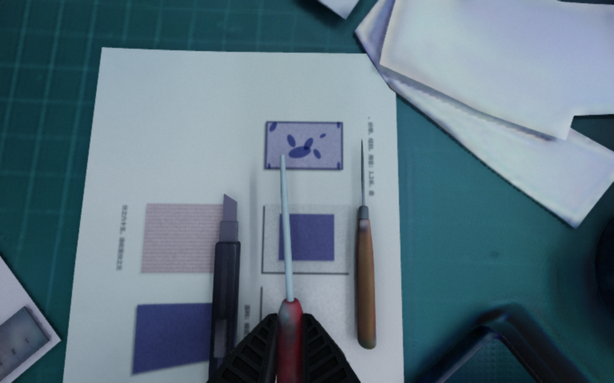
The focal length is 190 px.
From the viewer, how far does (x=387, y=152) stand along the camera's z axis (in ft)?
0.437

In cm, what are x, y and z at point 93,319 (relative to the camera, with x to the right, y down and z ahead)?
(-13.6, 8.1, 12.1)

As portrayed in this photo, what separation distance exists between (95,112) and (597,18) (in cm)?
37.0

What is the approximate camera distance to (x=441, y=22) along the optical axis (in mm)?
138

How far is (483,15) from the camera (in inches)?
5.49

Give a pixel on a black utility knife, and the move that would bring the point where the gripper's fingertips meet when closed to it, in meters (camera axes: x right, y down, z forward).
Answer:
(226, 323), offset (-0.040, 0.006, 0.018)

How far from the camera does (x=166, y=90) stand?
13.6cm

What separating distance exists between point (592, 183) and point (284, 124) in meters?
0.218

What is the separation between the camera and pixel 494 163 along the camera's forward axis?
0.437ft

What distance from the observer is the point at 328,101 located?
0.447ft

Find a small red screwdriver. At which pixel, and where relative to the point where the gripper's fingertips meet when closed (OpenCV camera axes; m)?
[294,352], offset (0.003, 0.003, -0.007)

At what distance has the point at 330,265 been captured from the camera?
0.127 metres

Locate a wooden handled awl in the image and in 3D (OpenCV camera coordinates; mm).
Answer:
[367,297], at (36, 64, 114)

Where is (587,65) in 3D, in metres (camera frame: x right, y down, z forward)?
(0.202, -0.091, 0.137)

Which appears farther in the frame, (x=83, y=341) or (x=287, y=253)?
(x=83, y=341)

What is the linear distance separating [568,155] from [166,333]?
0.979 ft

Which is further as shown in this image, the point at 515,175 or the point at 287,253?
the point at 515,175

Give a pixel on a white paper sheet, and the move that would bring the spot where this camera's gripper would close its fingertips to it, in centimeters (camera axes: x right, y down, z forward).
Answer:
[10, 298], offset (-18.5, -0.3, 2.7)

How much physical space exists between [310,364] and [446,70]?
7.50 inches

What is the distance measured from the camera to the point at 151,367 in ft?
0.394
